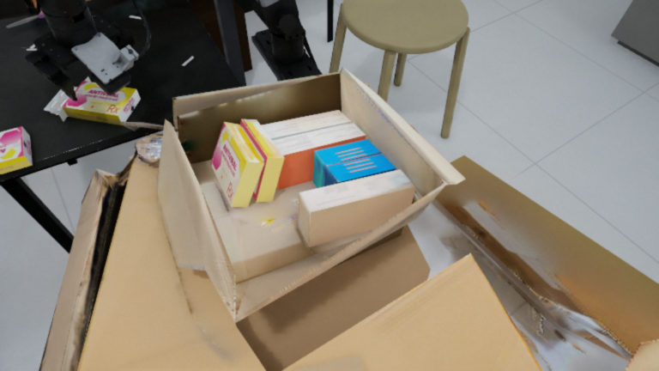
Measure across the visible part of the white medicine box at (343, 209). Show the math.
Real size ≈ 15.0 cm
Opposite edges: (298, 221), (414, 192)
Apparent size = √((414 − 298)² + (221 − 192)²) = 120 px
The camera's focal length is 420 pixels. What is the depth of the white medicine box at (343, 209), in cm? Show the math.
Distance = focal length × real size ÷ apparent size = 420 × 15.0 ÷ 120 = 52.5 cm
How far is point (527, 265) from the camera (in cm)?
94.2
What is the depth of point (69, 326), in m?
0.469
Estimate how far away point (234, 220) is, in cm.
54.6
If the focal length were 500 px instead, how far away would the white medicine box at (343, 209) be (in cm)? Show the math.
Distance = focal length × real size ÷ apparent size = 500 × 15.0 ÷ 120 = 62.5 cm
